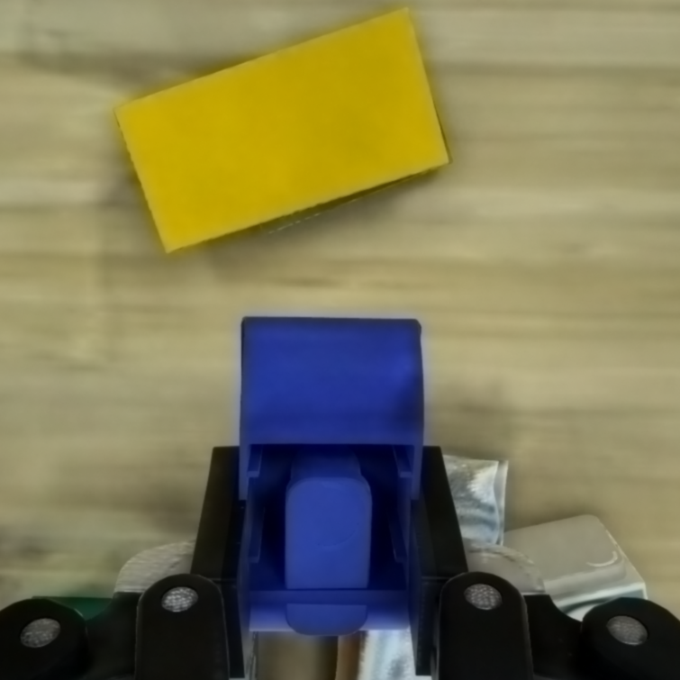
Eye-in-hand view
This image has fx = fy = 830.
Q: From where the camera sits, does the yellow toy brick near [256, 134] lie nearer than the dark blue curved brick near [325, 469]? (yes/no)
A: no
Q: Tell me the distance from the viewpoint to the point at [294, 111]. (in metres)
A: 0.173 m
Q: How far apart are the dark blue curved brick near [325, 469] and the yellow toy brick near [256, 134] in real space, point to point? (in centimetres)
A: 7.3 cm
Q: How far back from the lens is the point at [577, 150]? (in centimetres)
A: 20.4 cm
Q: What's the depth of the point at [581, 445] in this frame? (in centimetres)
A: 22.5 cm
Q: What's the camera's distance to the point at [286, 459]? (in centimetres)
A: 16.0 cm
